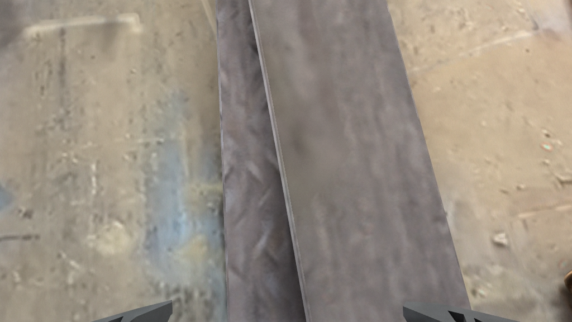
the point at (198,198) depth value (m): 0.204
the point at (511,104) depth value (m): 0.230
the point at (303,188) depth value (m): 0.152
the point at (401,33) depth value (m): 0.237
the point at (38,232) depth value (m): 0.195
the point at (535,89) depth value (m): 0.234
